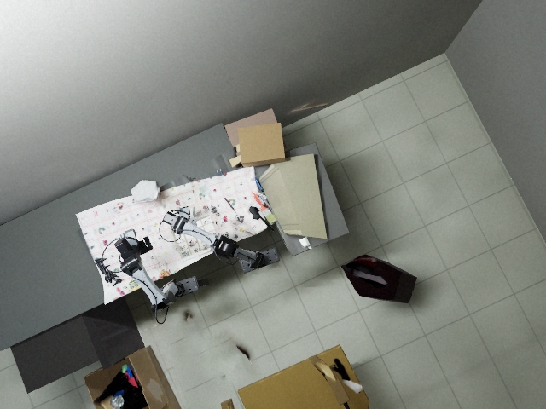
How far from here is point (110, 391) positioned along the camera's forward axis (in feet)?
10.124

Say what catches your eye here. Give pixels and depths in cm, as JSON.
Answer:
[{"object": "cardboard box", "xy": [266, 150], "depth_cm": 259.2}, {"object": "large beige slab", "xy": [302, 196], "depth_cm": 267.0}]

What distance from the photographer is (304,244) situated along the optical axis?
265.9cm

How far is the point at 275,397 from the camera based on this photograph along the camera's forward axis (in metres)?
2.870

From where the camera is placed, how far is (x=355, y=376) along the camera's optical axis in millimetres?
2861

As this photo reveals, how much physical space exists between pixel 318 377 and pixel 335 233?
2.870 feet

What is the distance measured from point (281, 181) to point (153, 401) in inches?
64.13

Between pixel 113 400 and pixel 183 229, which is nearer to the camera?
pixel 183 229

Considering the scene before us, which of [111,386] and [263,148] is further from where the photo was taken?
[111,386]

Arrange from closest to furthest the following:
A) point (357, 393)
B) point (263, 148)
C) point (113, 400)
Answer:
point (263, 148) < point (357, 393) < point (113, 400)

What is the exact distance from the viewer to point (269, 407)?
2.866m

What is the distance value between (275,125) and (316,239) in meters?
0.649

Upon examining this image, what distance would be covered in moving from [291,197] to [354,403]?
1.252 meters

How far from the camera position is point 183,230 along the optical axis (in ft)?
7.585

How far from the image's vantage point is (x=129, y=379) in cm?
306.0

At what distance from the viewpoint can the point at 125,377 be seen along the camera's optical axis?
3068mm

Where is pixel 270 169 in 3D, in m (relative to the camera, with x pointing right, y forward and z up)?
(-0.016, 2.705, 0.189)

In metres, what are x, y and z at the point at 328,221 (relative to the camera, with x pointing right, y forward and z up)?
(0.298, 2.677, -0.095)
